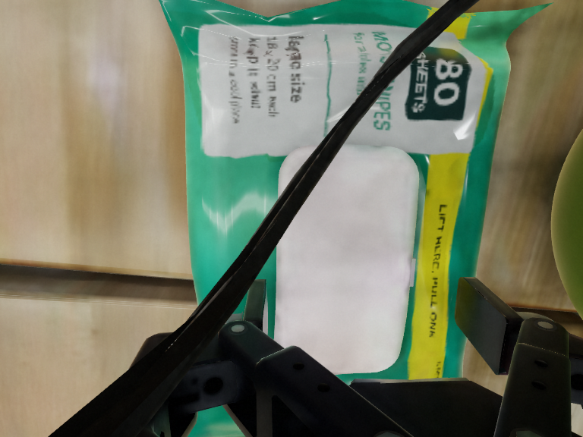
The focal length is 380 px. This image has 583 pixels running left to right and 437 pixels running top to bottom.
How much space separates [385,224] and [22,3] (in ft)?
0.629

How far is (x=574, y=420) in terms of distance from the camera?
26.4 centimetres

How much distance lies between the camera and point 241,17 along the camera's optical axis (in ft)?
0.486

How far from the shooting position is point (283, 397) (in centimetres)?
8.4

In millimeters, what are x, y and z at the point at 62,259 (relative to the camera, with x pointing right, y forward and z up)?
(-125, 204, -22)

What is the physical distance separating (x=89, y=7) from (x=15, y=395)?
220 mm

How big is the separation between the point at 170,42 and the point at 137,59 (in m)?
0.018

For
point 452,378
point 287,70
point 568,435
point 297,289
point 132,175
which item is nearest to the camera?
point 568,435

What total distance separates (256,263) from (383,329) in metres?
0.129

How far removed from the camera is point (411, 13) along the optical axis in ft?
0.537

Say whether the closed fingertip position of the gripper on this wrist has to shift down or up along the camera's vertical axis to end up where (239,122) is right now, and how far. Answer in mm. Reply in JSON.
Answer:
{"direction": "up", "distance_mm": 70}

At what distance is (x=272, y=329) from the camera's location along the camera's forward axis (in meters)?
0.184

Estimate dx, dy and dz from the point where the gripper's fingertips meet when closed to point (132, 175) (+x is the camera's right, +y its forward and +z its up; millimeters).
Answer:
(-113, 26, 54)

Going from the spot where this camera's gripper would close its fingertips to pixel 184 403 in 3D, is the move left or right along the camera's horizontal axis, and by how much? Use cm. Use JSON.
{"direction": "left", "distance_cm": 6.0}

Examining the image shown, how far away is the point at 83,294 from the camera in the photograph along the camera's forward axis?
21.3 cm

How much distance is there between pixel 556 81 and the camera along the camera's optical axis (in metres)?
0.200

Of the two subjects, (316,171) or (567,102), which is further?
(567,102)

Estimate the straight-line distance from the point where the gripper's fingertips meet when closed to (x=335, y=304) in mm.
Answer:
14

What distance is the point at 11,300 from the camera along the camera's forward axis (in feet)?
0.681

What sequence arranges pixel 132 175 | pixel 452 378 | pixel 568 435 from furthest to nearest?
pixel 132 175 > pixel 452 378 > pixel 568 435

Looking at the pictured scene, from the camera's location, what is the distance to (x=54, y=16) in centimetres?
17.3

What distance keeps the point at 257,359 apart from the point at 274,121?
95 millimetres

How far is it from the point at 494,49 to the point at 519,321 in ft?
0.387

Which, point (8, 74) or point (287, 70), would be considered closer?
point (287, 70)

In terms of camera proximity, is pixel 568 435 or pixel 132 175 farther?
pixel 132 175

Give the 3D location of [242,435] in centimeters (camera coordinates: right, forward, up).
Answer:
(-2.8, 21.3, -12.4)

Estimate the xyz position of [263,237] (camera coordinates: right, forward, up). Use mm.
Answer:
(-6, 73, -4)
